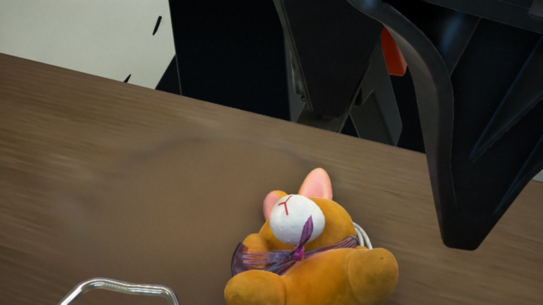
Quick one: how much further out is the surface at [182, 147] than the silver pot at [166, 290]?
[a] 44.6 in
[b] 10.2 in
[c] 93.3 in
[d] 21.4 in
b
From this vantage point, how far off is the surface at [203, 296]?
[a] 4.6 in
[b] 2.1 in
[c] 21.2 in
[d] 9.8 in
c
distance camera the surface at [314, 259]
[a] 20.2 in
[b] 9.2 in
a
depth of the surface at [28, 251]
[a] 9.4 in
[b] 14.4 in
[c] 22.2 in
c
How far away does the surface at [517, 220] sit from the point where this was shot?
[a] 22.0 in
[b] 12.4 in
a
